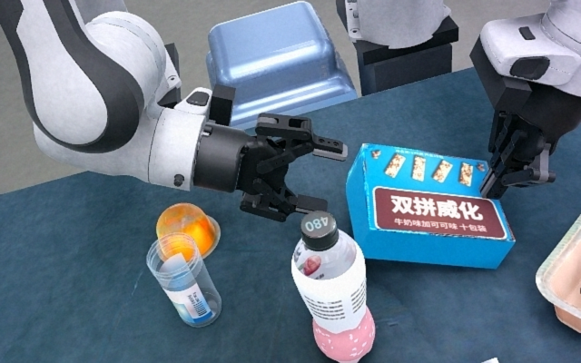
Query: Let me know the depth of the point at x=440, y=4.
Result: The depth is 38.0 inches.
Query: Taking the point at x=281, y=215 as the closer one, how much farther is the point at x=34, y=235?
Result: Around 5.7 inches, I think.
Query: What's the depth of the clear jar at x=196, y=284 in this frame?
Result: 24.1 inches, roughly.
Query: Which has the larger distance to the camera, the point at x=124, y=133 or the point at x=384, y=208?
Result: The more distant is the point at x=384, y=208.
